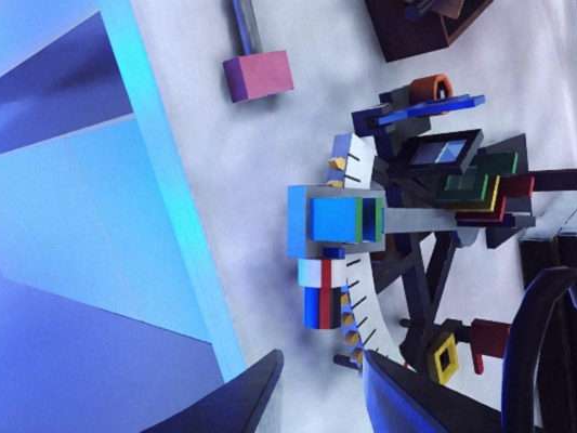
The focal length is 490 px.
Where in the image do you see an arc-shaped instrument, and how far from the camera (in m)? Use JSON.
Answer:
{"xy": [355, 222], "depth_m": 0.171}

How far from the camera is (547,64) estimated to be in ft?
1.696

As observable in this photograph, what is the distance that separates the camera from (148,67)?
0.192m

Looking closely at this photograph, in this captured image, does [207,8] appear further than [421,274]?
No

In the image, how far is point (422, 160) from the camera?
23.0cm

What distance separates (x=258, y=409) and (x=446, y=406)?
4.5 centimetres

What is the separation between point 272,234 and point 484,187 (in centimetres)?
10.3

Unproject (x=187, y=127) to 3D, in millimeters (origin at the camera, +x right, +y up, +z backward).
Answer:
(-42, 37, -202)

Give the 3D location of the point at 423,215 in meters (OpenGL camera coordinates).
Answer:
(0.069, 0.000, -0.251)

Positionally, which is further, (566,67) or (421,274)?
(566,67)

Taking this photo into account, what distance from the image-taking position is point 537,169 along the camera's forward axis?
1.633 feet

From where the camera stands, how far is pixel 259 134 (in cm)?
23.0

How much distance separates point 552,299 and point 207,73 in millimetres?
158

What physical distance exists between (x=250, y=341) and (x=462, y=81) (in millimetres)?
269

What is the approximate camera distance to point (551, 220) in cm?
48.1

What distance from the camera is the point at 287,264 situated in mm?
244

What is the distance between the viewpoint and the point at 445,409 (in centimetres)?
11.6

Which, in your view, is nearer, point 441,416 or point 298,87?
point 441,416

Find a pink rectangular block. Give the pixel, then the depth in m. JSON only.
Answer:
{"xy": [270, 66], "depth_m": 0.219}
